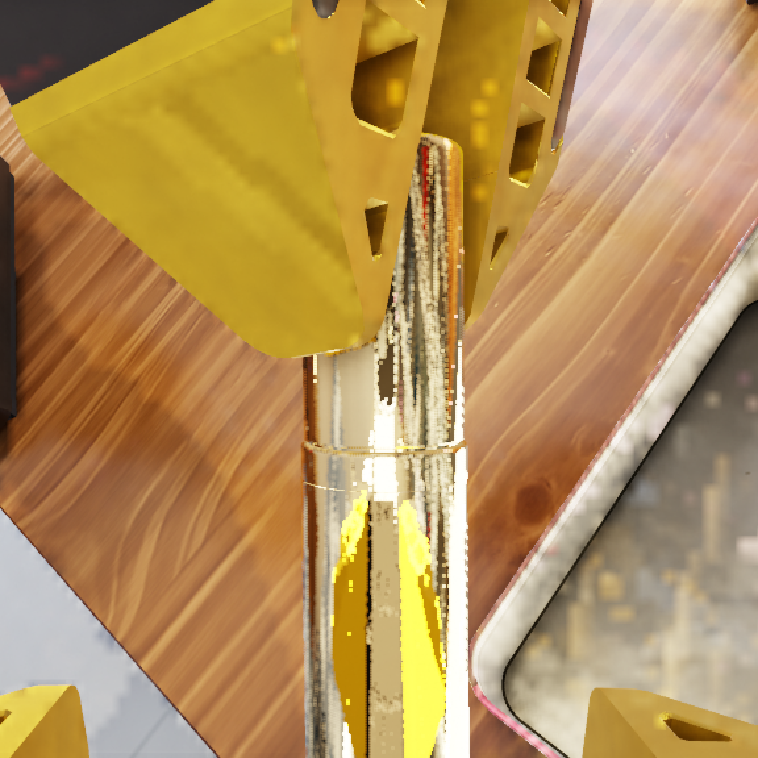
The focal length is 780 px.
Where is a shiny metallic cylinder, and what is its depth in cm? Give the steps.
Location: (395, 654)
Edges: (302, 618), (468, 616)
Size in pixels = √((468 − 302)² + (618 − 616)²) = 166 px
Physical size ≈ 2.0 cm
Depth = focal length × physical size / size in pixels = 780 × 2.0 / 166 = 9.4 cm
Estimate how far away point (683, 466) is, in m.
0.276
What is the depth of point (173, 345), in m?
0.389
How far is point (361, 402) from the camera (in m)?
0.091
